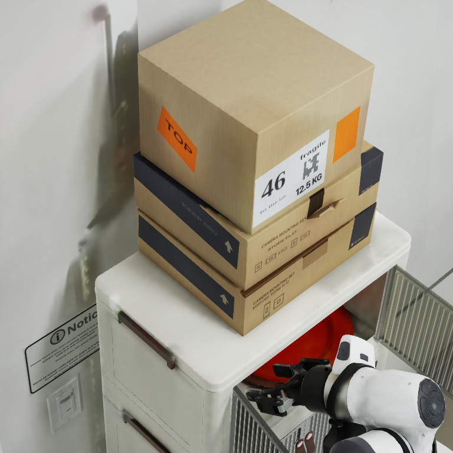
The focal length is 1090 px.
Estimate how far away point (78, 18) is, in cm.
152.7
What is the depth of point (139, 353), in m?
1.752
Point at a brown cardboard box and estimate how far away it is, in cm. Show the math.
Location: (204, 108)
Edges: (163, 40), (344, 173)
Size in the image = √((344 − 163)² + (173 − 40)²) = 225 px
Real size ≈ 33.5 cm
Distance = focal length × real size / size in the image = 1090 × 33.5 / 225 = 162.3 cm
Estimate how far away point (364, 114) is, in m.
1.620
